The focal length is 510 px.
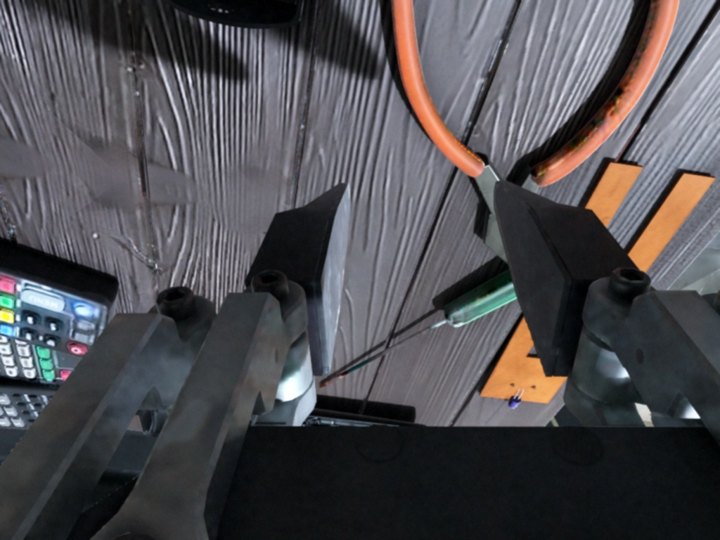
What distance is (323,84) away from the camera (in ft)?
0.547

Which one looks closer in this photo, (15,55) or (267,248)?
(267,248)

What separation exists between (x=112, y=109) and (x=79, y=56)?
0.060ft

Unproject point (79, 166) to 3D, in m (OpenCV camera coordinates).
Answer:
(-0.105, -0.039, 0.192)

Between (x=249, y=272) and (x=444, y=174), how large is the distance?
120 millimetres

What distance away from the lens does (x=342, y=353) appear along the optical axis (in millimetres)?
264

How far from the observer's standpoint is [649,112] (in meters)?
0.170

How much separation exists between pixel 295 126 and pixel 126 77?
0.057 metres

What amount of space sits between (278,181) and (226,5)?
65 mm

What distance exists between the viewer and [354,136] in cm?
17.9

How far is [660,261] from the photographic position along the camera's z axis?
21.3cm

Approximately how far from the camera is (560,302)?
0.083 meters

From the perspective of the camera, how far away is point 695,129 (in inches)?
6.78

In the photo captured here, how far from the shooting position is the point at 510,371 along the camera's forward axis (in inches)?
10.45

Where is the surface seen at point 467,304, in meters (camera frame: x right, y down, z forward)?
(0.046, 0.015, 0.221)

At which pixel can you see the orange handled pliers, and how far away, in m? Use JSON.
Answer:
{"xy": [538, 175], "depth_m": 0.177}

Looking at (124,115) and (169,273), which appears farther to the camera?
(169,273)

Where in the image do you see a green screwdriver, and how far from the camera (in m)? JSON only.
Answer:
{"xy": [491, 295], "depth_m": 0.215}

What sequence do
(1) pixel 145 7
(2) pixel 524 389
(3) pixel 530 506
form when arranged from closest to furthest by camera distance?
(3) pixel 530 506
(1) pixel 145 7
(2) pixel 524 389
